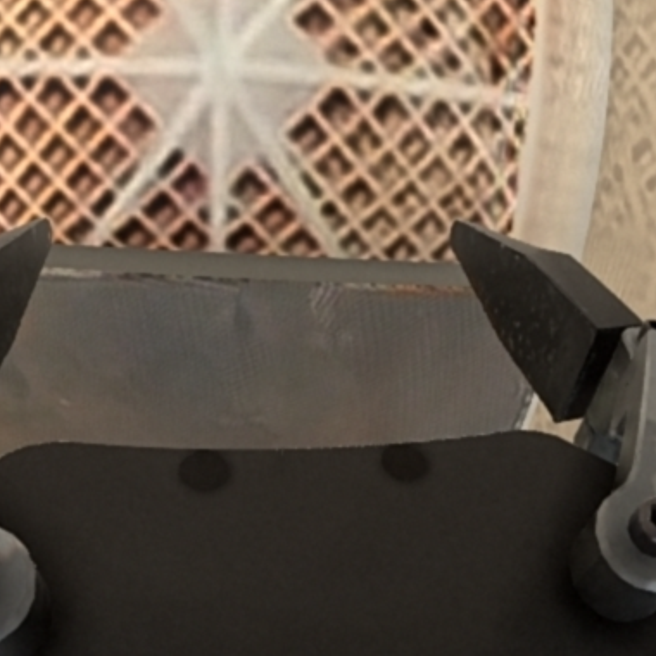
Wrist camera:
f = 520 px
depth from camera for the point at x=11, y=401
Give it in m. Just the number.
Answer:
0.154
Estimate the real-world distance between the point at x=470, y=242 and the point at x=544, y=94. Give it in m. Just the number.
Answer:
0.089
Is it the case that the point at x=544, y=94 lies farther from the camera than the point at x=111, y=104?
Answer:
yes
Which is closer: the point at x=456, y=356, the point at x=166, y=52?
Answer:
point at x=166, y=52
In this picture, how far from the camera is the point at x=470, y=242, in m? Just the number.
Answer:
0.121
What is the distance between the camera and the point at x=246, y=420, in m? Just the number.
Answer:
0.172
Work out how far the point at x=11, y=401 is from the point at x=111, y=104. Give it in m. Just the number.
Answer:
0.108
